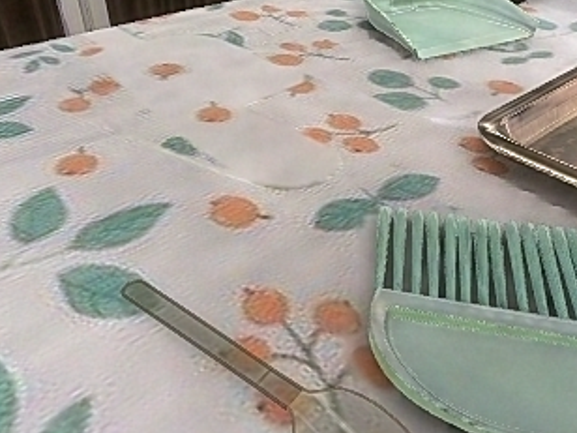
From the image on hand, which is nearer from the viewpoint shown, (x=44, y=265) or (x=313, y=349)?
(x=313, y=349)

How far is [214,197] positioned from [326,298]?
0.085m

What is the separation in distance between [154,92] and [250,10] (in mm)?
201

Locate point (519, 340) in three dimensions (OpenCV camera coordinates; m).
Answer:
(0.082, 0.044, 0.172)

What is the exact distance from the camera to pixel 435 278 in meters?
0.195

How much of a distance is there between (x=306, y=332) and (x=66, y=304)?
0.094 m

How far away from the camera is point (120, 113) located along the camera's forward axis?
0.316 m

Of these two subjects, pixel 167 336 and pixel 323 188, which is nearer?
pixel 167 336

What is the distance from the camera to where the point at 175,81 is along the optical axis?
35.6 centimetres

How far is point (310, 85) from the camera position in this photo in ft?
1.169

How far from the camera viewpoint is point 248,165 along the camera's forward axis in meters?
0.270

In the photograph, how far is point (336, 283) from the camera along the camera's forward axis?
0.658 ft

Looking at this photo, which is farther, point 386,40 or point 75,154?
point 386,40

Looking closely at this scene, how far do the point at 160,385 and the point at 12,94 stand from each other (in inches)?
10.46

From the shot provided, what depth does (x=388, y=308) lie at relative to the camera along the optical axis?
17.7 centimetres

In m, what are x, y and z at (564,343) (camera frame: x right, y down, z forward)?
(0.097, 0.045, 0.171)

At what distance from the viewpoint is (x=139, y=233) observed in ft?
0.732
